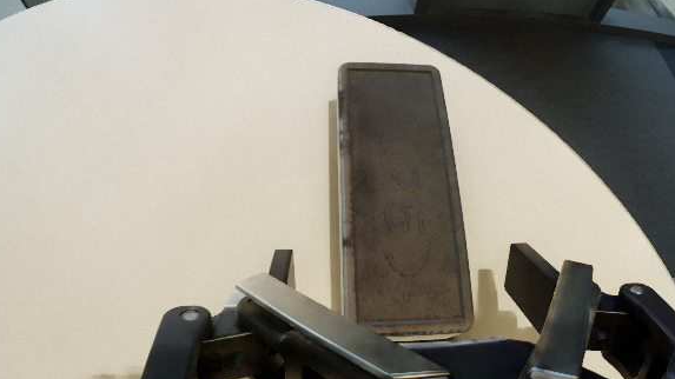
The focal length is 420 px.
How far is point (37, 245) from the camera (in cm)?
18.0
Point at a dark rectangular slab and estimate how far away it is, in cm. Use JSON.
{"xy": [388, 132], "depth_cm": 17.7}
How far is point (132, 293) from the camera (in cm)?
17.5
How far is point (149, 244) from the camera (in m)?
0.18
